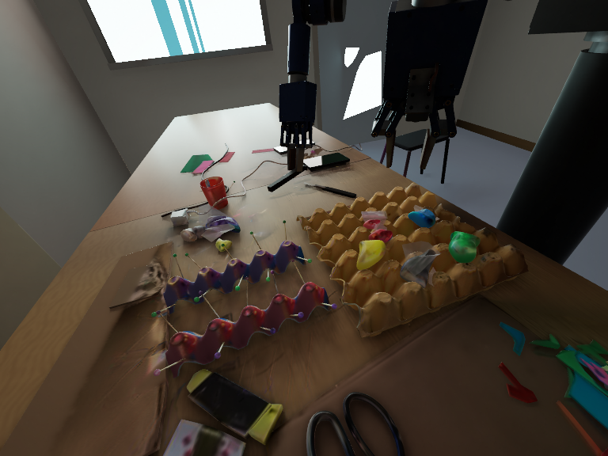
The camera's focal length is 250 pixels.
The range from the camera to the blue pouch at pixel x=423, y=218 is forty-six centimetres.
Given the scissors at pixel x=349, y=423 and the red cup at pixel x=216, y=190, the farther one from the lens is the red cup.
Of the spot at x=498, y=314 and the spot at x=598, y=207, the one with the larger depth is the spot at x=598, y=207.
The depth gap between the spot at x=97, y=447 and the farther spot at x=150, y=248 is twenty-seven centimetres.
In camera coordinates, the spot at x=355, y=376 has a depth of thirty-one centimetres.
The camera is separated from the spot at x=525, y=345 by thirty-one centimetres.
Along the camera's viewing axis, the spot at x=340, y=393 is twenty-nine centimetres out.
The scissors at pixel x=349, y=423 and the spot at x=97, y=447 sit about twenty-eight centimetres from each other.
